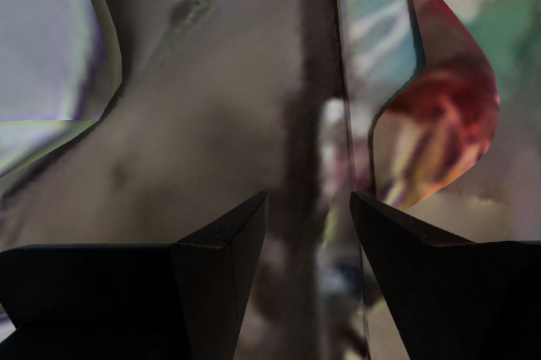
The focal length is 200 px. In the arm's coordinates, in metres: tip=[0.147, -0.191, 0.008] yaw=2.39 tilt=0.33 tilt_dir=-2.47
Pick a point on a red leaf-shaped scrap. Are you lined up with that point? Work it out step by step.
Red leaf-shaped scrap: at (462, 76)
Spot straight below the gripper: (299, 187)
Error right in the picture ≈ 0.118 m
Error up in the picture ≈ 0.087 m
Picture right, in the arm's axes = (cos(yaw), sin(yaw)) = (cos(2.39), sin(2.39)) = (-0.731, 0.683)
Picture up, in the arm's axes = (-sin(yaw), cos(yaw)) = (-0.683, -0.731)
Move = error right × picture right + error up × picture up = 0.118 × (-0.731, 0.683) + 0.087 × (-0.683, -0.731) = (-0.146, 0.017) m
Target = tip + move = (0.147, -0.191) + (-0.146, 0.017) = (0.001, -0.174) m
Distance to move = √((-0.146)² + 0.017²) = 0.147 m
Lined up (within 0.02 m)? 0.147 ≥ 0.02, so no
